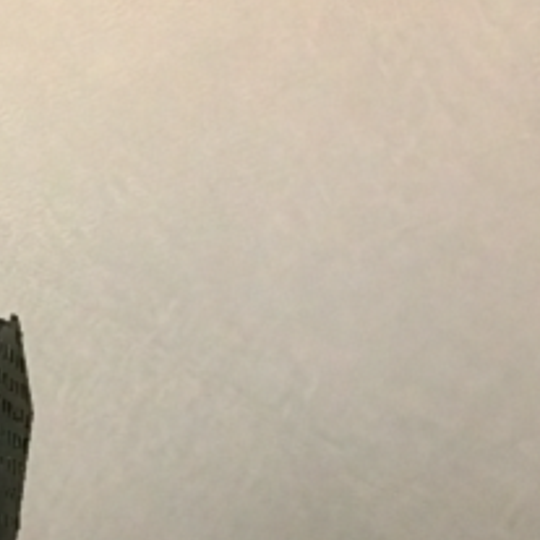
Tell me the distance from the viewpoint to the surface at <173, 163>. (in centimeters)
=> About 58.8 centimeters.
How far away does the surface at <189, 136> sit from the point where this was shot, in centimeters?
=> About 58.9 centimeters.
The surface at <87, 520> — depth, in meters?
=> About 0.545 meters.
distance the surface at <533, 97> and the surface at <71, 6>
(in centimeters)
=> About 22.8 centimeters.
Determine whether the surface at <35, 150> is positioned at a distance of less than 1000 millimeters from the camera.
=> Yes.
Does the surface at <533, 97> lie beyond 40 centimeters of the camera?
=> Yes.
